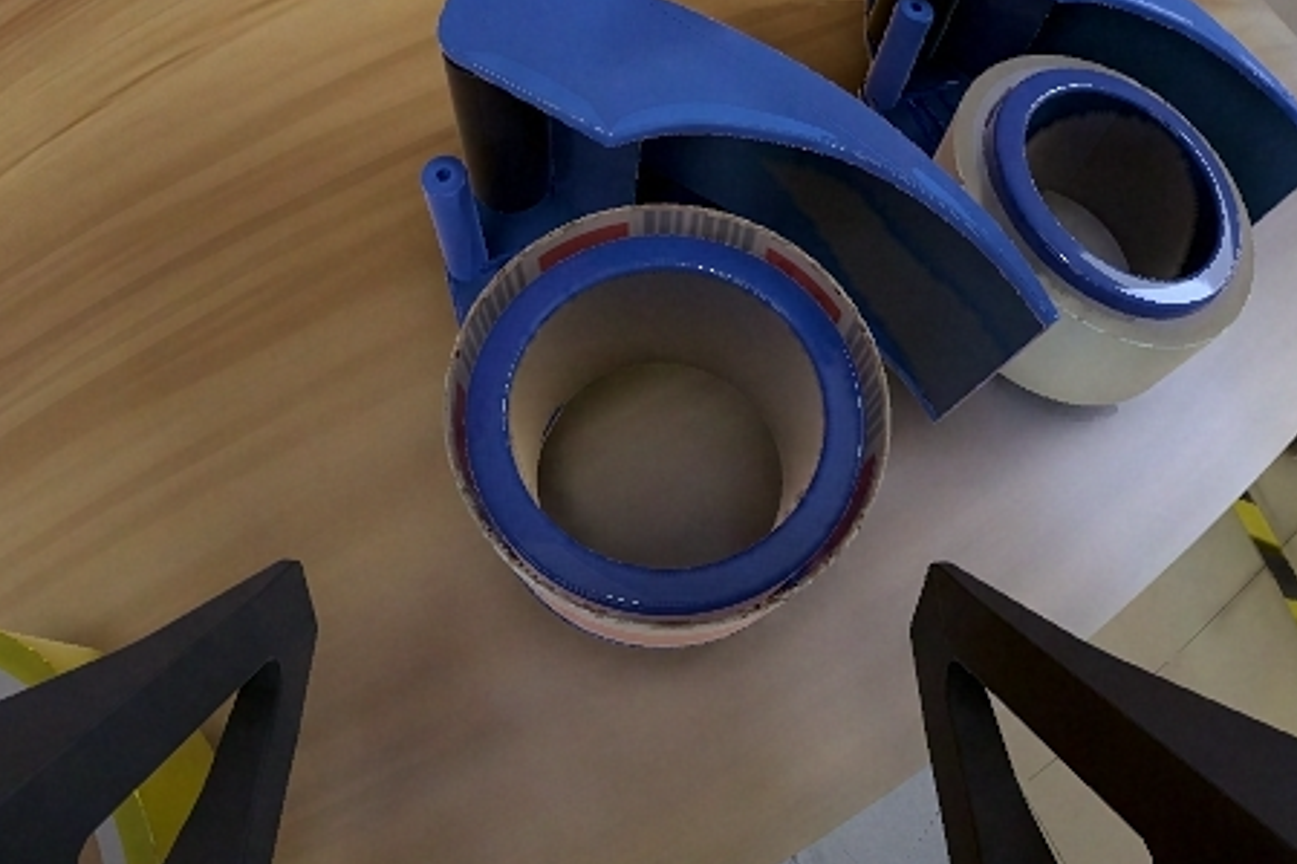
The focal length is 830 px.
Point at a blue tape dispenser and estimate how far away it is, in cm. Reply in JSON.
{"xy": [1136, 174], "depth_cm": 20.4}
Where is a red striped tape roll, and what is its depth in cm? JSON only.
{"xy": [853, 322], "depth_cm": 14.9}
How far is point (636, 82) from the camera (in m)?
0.156
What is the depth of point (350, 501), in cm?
18.4
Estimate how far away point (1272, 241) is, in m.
0.236
